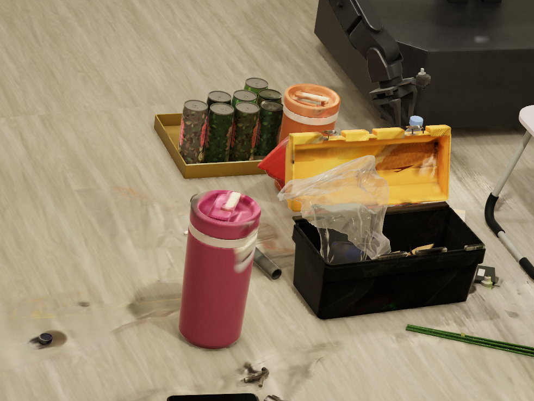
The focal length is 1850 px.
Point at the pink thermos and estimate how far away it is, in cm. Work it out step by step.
Position in the image: (204, 320)
Edges: (211, 349), (227, 190)
Size in the image = √((227 − 211)² + (349 − 190)²) = 160 px
Physical size ≈ 30.9 cm
Depth = focal length × physical size / size in the image = 1850 × 30.9 / 160 = 357.3 cm
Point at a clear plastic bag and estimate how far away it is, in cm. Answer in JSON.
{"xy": [353, 187], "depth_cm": 373.5}
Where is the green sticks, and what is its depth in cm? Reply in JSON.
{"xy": [491, 342], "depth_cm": 371.8}
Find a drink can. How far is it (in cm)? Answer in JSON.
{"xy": [187, 137], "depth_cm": 415.4}
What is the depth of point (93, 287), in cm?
369.9
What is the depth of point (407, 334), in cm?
371.4
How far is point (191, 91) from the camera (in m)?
4.538
